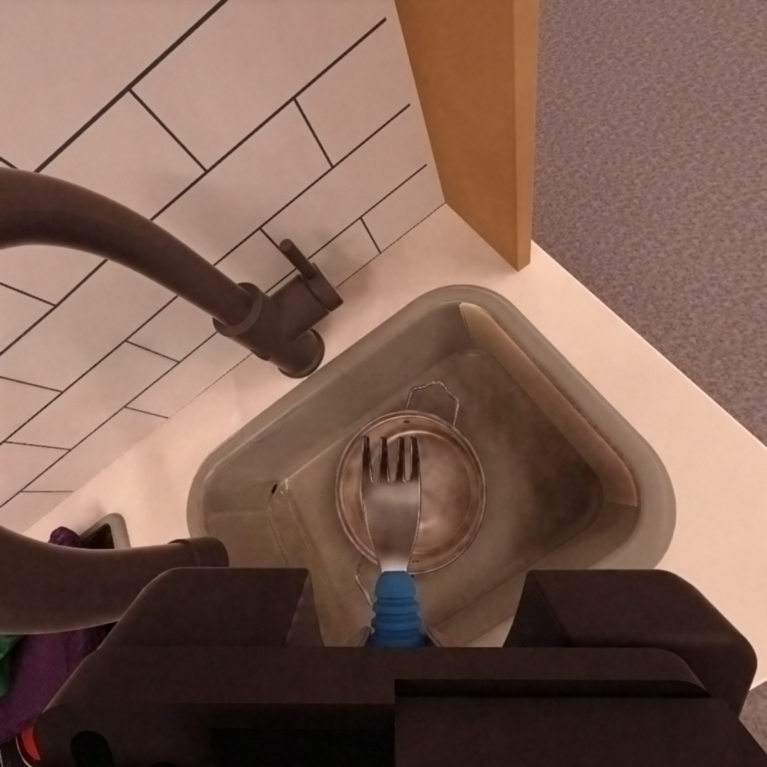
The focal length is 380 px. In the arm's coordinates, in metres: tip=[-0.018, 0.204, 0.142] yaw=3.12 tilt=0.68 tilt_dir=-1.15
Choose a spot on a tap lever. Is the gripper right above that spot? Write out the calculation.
Tap lever: at (296, 257)
Spot straight below the gripper: (448, 581)
Error right in the picture ≈ -0.045 m
Error up in the picture ≈ 0.165 m
Picture right, in the arm's axes = (cos(yaw), sin(yaw)) = (cos(3.12), sin(3.12)) = (-1.000, 0.022)
Picture up, in the arm's axes = (-sin(yaw), cos(yaw)) = (-0.022, -1.000)
Move = error right × picture right + error up × picture up = -0.045 × (-1.000, 0.022) + 0.165 × (-0.022, -1.000) = (0.041, -0.166) m
Goal = tip + move = (-0.018, 0.204) + (0.041, -0.166) = (0.023, 0.038) m
Distance to move = √(0.041² + (-0.166)²) = 0.171 m
Lined up (within 0.02 m)? 0.171 ≥ 0.02, so no
